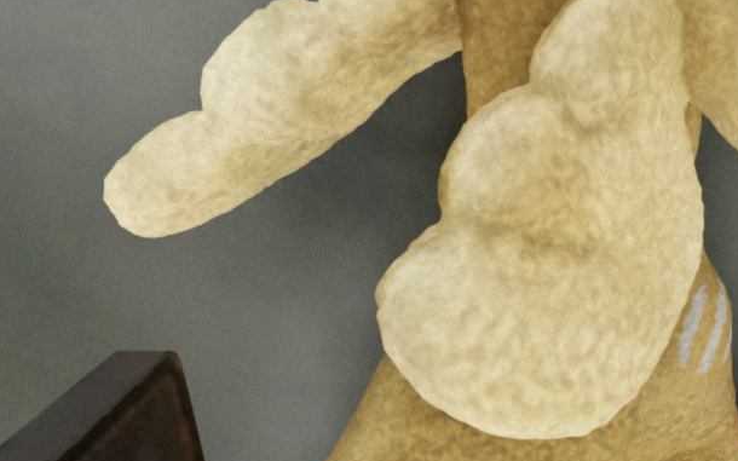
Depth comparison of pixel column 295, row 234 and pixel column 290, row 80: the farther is pixel column 295, row 234.
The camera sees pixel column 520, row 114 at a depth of 7.1 centimetres.
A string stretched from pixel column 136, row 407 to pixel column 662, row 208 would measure 6.7 centimetres.
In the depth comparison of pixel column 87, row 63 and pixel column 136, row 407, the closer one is pixel column 136, row 407.
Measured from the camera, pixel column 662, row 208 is 8.2 centimetres away.
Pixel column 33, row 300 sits 18.4 centimetres from the camera.
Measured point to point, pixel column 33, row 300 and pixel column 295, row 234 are 7.0 centimetres apart.
